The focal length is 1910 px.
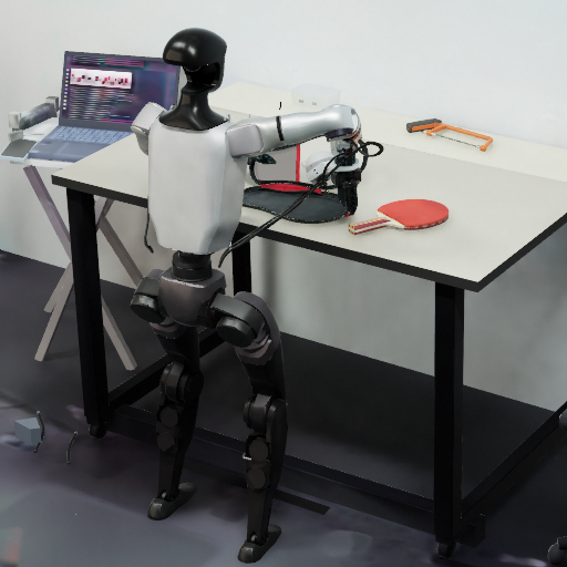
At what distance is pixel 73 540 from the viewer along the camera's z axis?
457.9 cm

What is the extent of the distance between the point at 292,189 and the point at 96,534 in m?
0.95

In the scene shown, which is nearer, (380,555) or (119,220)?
(380,555)

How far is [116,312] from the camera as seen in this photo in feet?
18.77

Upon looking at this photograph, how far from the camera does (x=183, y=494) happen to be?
472.1 centimetres

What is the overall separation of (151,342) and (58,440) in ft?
1.97

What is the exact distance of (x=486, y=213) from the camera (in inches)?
173.92

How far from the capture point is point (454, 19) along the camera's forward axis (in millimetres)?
4835

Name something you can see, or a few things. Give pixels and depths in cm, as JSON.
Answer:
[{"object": "red table tennis paddle", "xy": [418, 215], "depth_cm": 437.5}, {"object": "clear plastic box", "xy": [321, 96], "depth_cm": 506.5}, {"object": "orange hacksaw", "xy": [425, 125], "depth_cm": 491.2}]

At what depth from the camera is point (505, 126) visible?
486.2 cm

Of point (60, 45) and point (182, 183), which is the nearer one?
point (182, 183)

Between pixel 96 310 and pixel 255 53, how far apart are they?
897mm

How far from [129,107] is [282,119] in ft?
4.45

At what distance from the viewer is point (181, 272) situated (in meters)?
4.22

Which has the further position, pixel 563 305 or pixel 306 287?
pixel 306 287

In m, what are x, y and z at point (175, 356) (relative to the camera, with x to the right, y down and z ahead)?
(-0.258, 0.173, 4.556)

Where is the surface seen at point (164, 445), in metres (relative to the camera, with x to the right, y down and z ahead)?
(-0.288, 0.393, 4.622)

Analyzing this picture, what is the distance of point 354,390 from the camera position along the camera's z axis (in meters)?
5.24
